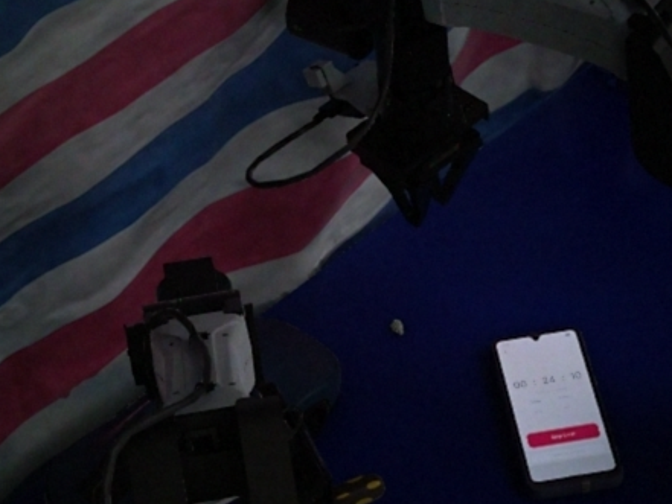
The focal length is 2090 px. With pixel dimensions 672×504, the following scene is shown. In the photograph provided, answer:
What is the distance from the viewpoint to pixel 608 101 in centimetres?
198.0

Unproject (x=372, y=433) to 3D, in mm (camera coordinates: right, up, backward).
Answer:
(30, -150, -1719)

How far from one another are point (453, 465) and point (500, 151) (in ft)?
1.23

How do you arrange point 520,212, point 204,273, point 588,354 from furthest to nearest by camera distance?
1. point 520,212
2. point 588,354
3. point 204,273

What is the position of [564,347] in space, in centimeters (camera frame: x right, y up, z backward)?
(19.2, -8.1, -174.8)

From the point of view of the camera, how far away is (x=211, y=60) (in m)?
1.63

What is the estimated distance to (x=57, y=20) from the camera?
1459mm

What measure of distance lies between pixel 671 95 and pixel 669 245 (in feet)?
1.49

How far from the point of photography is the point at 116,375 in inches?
69.17

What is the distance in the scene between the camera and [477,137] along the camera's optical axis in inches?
65.56

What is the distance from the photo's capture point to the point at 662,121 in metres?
1.42

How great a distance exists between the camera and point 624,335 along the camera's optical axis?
1.77 metres

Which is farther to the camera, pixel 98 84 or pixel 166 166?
pixel 166 166

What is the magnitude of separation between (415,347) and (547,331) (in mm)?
114

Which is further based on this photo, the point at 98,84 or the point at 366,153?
the point at 366,153

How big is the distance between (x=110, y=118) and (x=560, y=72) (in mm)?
561

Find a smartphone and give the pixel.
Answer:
(556, 385)

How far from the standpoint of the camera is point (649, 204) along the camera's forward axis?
1.88 metres
